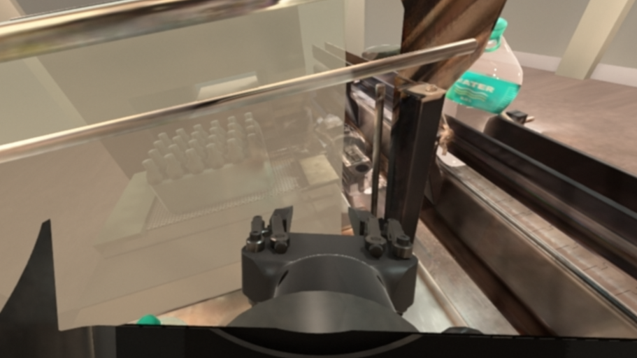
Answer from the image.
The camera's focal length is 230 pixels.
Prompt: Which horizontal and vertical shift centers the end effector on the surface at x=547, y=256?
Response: Needs 40 centimetres to the right and 13 centimetres down to point at the surface at x=547, y=256.

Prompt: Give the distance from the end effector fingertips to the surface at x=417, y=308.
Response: roughly 41 centimetres

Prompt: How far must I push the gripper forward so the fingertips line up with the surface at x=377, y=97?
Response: Something like 21 centimetres.

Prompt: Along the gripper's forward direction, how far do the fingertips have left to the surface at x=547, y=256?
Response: 17 centimetres ahead.

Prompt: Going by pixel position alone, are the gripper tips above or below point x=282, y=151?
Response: In the picture, the gripper tips are below point x=282, y=151.

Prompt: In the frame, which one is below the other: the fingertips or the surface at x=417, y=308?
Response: In the frame, the surface at x=417, y=308 is below the fingertips.

